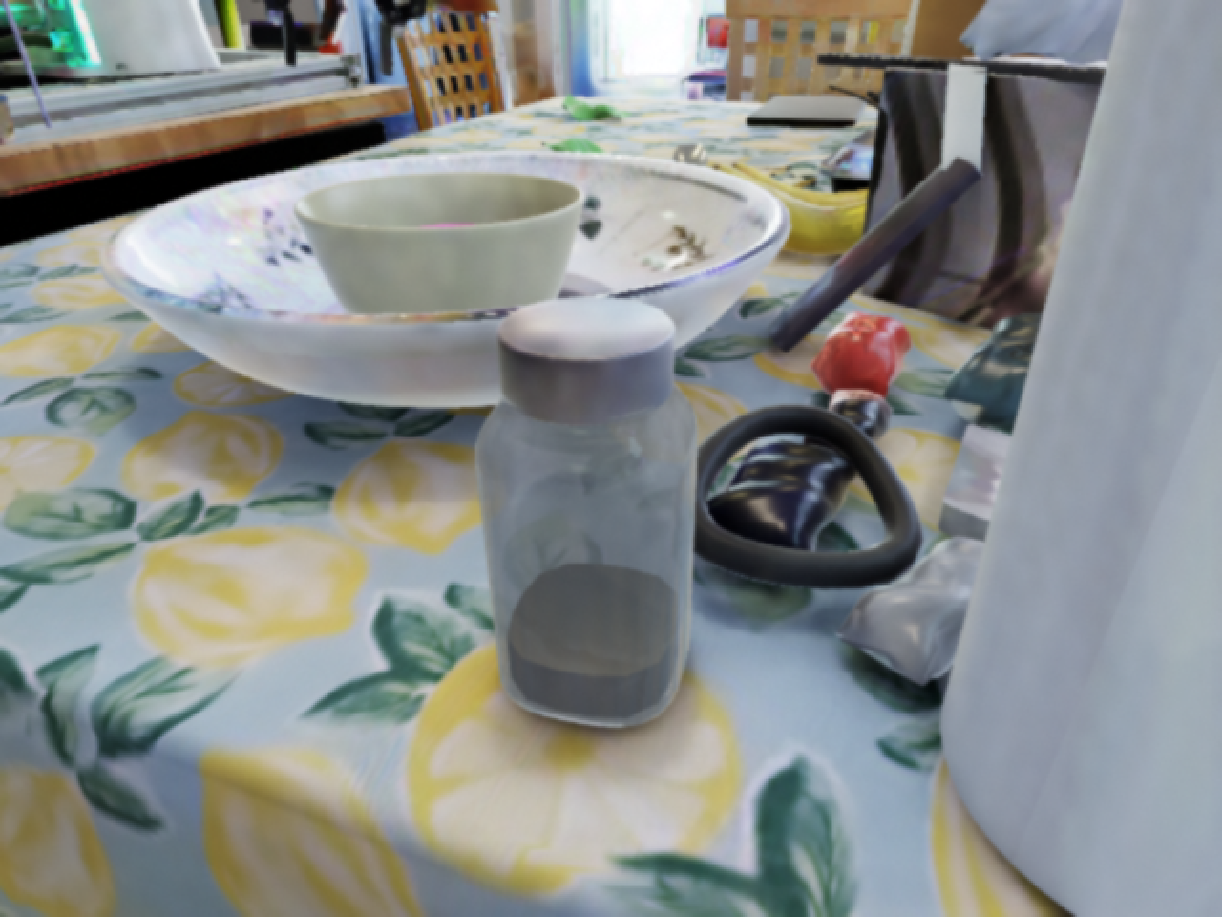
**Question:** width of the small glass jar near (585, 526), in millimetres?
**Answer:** 52 mm

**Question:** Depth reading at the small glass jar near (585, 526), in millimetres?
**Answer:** 184 mm

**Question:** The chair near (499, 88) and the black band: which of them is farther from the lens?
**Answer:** the chair

